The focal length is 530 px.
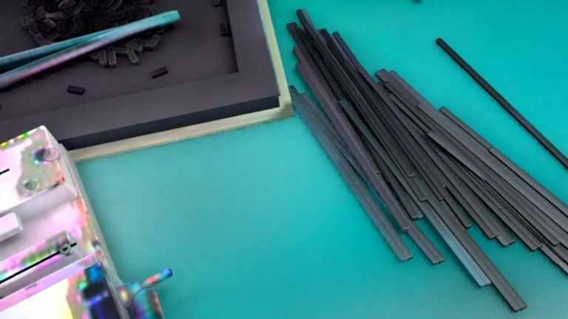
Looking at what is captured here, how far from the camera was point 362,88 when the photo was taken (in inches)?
10.48

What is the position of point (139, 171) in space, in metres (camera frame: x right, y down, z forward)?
(-0.070, 0.006, 0.256)

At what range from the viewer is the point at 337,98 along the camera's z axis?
0.265m

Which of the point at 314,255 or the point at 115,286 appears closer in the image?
the point at 115,286

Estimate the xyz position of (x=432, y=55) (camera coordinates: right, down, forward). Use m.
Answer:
(0.078, -0.055, 0.279)

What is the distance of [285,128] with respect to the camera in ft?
0.860

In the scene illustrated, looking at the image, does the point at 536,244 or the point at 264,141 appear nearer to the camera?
the point at 536,244

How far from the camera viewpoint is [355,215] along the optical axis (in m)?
0.234

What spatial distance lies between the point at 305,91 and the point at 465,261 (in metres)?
0.115

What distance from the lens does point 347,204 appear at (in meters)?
0.237

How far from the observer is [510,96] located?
261mm

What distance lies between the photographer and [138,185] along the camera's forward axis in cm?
25.2

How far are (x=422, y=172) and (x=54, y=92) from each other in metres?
0.195

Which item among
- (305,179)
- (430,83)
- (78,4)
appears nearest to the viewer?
(305,179)

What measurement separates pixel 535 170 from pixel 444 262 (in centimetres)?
6.3

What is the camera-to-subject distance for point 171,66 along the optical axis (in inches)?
11.18
